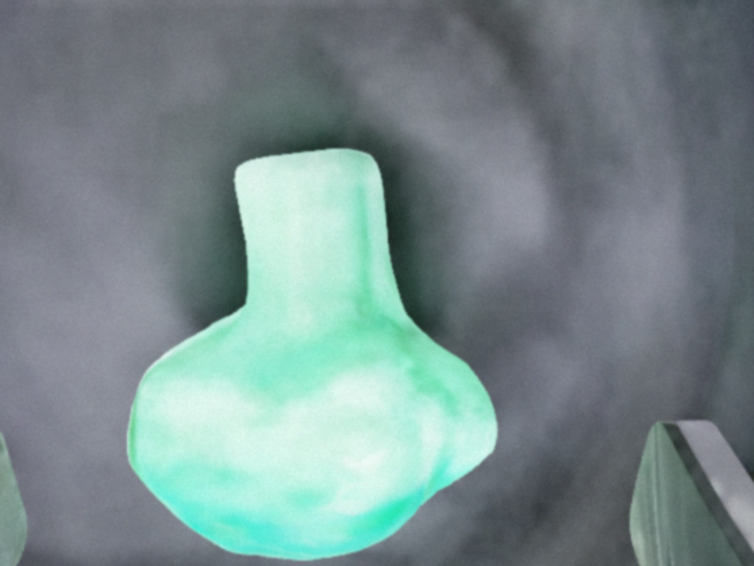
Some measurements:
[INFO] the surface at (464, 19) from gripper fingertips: 0.07 m.
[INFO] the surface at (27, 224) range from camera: 0.12 m.
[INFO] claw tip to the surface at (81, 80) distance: 0.07 m.
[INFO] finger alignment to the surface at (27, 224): Left by 0.05 m, then up by 0.02 m.
